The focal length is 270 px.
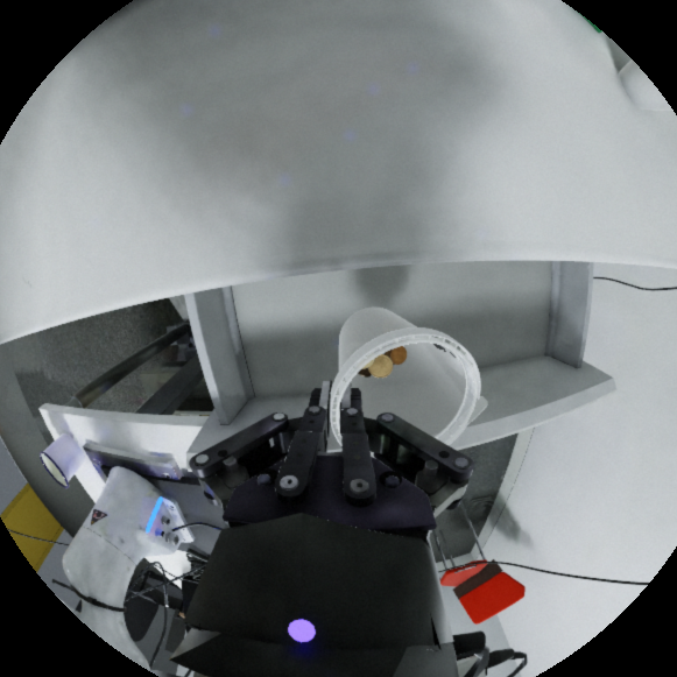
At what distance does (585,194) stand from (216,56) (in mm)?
252

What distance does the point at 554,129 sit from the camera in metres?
0.098

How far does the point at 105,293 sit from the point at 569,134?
1.067 ft

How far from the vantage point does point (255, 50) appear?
0.084 m

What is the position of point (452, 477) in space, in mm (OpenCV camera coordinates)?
(48, 59, 97)

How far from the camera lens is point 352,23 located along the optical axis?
79 millimetres

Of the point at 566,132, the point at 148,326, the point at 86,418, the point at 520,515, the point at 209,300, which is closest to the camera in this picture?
the point at 566,132

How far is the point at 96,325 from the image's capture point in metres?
1.020

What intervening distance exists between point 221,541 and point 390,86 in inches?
7.92

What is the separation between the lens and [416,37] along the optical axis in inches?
3.22

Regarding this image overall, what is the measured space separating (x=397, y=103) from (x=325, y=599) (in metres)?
0.187

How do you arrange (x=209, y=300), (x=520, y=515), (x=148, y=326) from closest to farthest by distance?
(x=209, y=300) → (x=148, y=326) → (x=520, y=515)

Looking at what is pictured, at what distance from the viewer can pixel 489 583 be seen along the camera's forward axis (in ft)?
3.002

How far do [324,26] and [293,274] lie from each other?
0.155m

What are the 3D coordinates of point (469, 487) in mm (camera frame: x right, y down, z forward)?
(841, 982, 1444)

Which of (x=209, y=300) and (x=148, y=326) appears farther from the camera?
(x=148, y=326)

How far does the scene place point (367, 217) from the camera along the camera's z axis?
120 mm

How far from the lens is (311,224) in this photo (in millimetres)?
120

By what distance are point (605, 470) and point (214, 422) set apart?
135.9 centimetres

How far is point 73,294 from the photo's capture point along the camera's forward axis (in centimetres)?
12.3

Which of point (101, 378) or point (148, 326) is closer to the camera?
point (101, 378)

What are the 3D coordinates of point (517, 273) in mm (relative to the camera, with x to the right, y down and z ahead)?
(263, -95, 330)

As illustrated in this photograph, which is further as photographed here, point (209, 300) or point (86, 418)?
point (86, 418)
